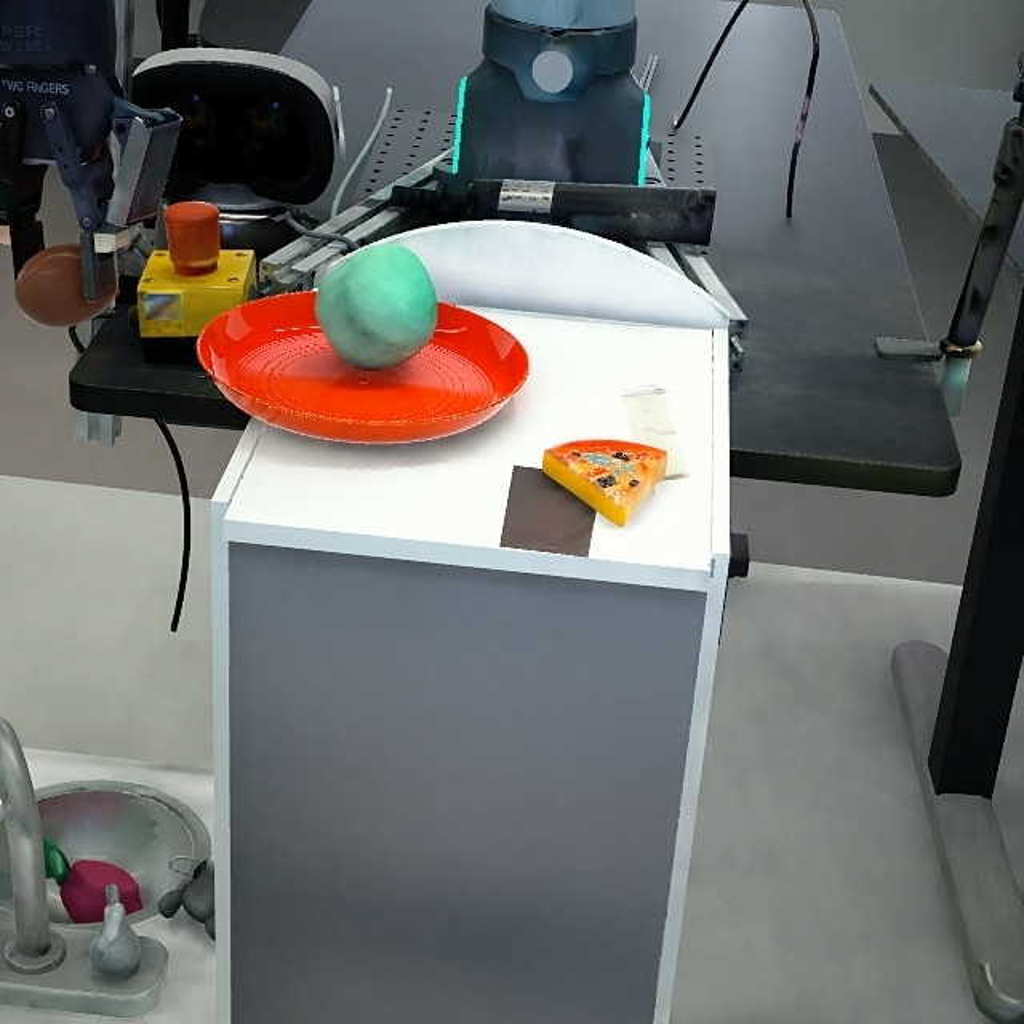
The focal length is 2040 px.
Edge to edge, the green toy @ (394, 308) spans 65mm.
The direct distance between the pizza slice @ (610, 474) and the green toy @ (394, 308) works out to 167mm.
